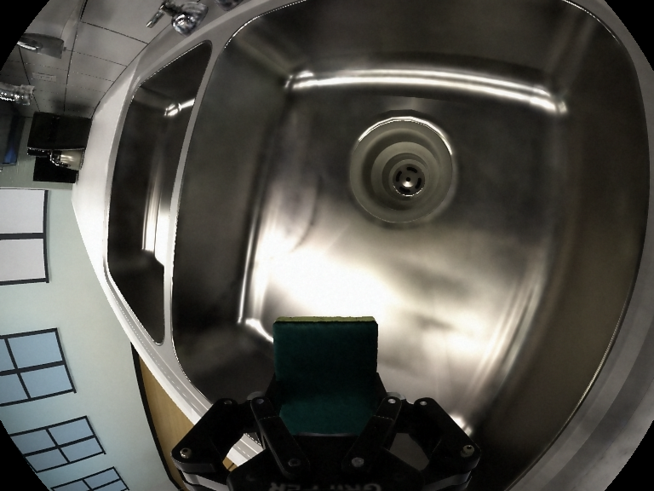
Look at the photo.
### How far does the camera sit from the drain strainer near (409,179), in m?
That's 0.291 m.

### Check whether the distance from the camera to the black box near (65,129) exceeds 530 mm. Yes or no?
yes

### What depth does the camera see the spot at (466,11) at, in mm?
115 mm from the camera.

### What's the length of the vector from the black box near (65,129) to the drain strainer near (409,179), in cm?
About 152.7 cm, straight-line.

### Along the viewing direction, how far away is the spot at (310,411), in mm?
Roughly 157 mm from the viewpoint.

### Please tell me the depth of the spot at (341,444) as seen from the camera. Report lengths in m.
The depth is 0.095 m.

